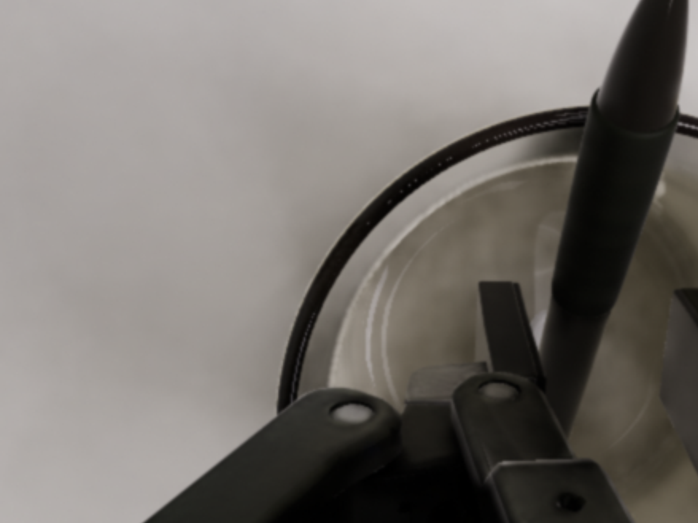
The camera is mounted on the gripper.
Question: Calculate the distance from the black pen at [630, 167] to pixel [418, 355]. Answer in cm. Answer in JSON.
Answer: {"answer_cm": 10}

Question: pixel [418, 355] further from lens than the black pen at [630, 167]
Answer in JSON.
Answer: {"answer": true}

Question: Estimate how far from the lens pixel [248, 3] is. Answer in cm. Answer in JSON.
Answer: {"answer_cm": 22}

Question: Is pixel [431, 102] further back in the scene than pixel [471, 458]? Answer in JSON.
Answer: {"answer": true}

